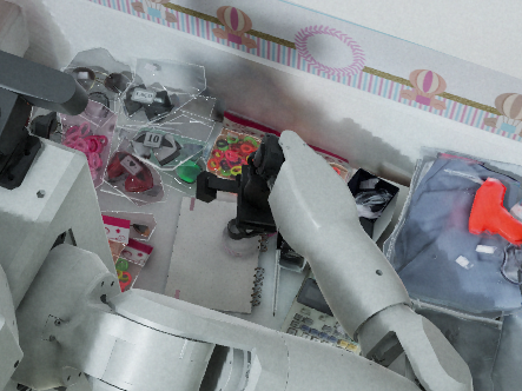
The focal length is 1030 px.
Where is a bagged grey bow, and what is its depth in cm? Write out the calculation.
Position in the image: (166, 151)
Edges: (120, 149), (207, 140)
Span in pixels = √((207 − 120)² + (149 − 140)²) = 87 px
True span ≈ 15.1 cm
Distance from the camera = focal length × true span ÷ span in pixels = 1030 × 15.1 ÷ 87 = 178.8 cm
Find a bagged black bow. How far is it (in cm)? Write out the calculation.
Position in the image: (156, 91)
Edges: (128, 86), (194, 96)
Span in pixels = √((194 − 128)² + (96 − 86)²) = 67 px
True span ≈ 11.7 cm
Distance from the camera = focal length × true span ÷ span in pixels = 1030 × 11.7 ÷ 67 = 179.9 cm
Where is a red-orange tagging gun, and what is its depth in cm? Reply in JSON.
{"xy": [482, 211], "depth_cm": 164.2}
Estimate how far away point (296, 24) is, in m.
1.607
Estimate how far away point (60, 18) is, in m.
1.819
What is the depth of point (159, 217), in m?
1.788
